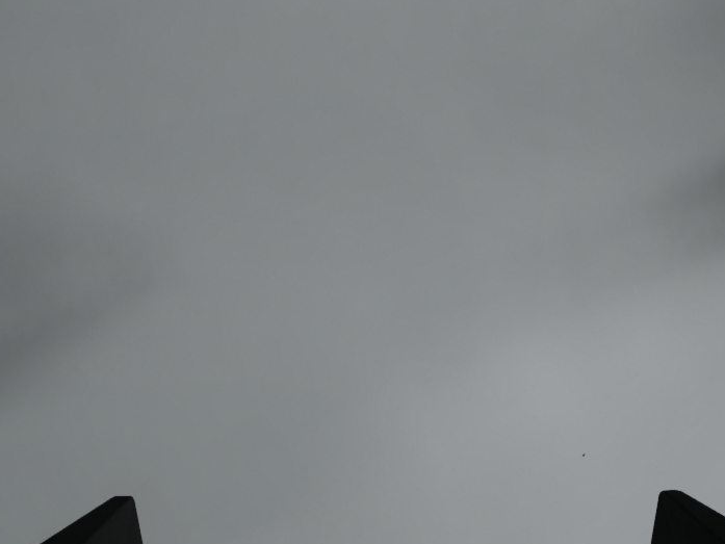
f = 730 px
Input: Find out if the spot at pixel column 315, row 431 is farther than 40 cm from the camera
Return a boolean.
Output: false
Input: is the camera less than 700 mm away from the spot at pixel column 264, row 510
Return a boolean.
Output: true
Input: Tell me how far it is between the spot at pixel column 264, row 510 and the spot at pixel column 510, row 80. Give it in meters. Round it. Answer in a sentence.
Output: The direct distance between the spot at pixel column 264, row 510 and the spot at pixel column 510, row 80 works out to 0.19 m.
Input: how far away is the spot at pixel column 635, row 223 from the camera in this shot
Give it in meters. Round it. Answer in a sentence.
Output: The spot at pixel column 635, row 223 is at a depth of 0.31 m.
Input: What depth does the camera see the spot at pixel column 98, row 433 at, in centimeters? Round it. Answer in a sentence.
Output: The spot at pixel column 98, row 433 is at a depth of 26 cm.
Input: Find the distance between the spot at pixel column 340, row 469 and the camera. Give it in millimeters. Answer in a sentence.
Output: From the lens, the spot at pixel column 340, row 469 is about 306 mm away.
